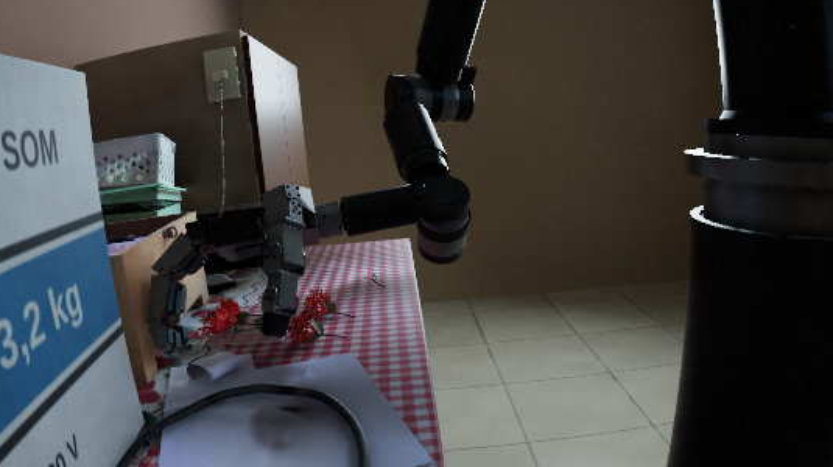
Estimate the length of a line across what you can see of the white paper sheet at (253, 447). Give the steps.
Real size ≈ 16.3 cm
Opposite edges: (159, 464), (350, 430)
Apparent size = √((350 - 159)² + (464 - 430)²) = 194 px
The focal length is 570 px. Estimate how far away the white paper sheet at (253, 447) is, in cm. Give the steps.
Distance = focal length · real size / apparent size = 570 · 16.3 / 194 = 47.9 cm
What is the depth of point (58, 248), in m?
0.381
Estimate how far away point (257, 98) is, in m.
1.268
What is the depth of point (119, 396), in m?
0.464
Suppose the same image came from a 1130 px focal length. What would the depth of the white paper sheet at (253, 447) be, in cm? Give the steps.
Distance = focal length · real size / apparent size = 1130 · 16.3 / 194 = 94.9 cm
